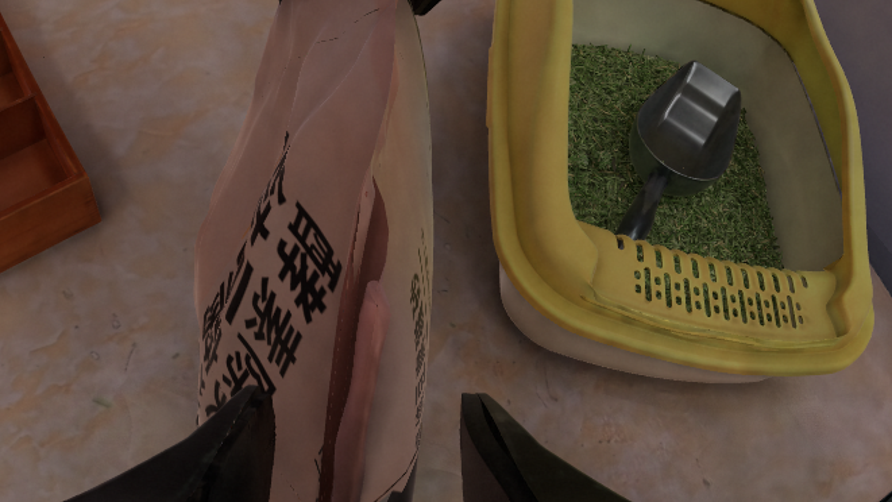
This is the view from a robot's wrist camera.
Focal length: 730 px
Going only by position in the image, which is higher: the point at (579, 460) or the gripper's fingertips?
The gripper's fingertips

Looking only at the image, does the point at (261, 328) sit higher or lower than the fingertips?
Higher

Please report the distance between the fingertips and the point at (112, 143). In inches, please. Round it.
Around 17 inches

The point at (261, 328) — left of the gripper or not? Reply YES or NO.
YES

